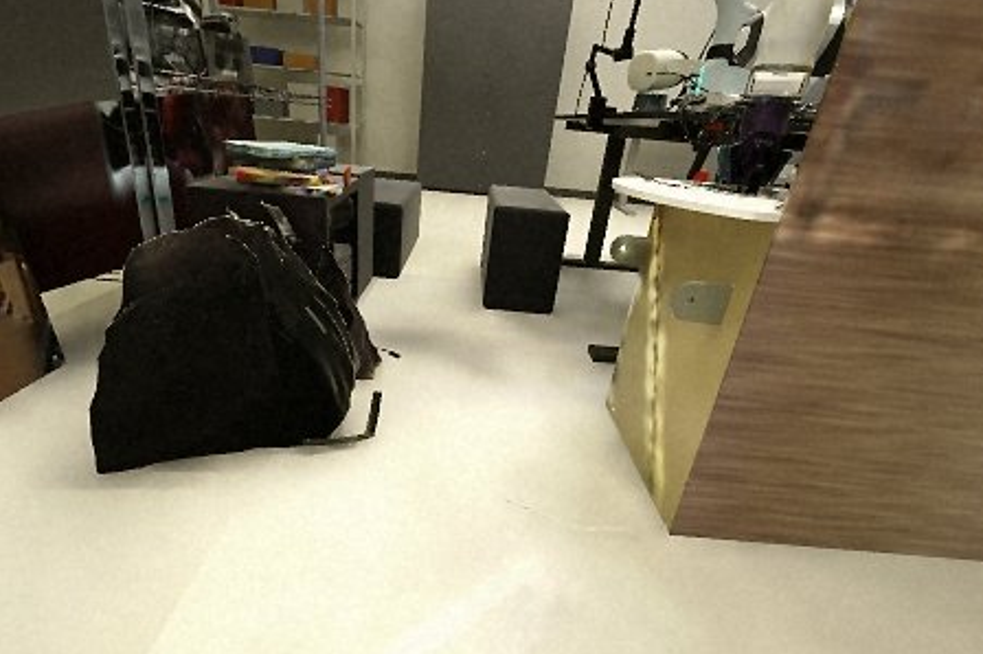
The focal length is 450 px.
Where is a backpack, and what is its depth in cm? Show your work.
Pixel: (200, 317)
Opposite edges: (210, 217), (240, 451)
Size in pixels = sqrt((240 - 210)^2 + (451 - 217)^2) = 236 px
Actual size: about 45.6 cm
Depth = focal length * actual size / size in pixels = 450 * 45.6 / 236 = 86.9 cm
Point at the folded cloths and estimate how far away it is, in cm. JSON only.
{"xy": [299, 161], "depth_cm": 106.2}
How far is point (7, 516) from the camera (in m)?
0.72
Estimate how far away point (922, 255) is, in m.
0.60
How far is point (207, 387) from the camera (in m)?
0.81
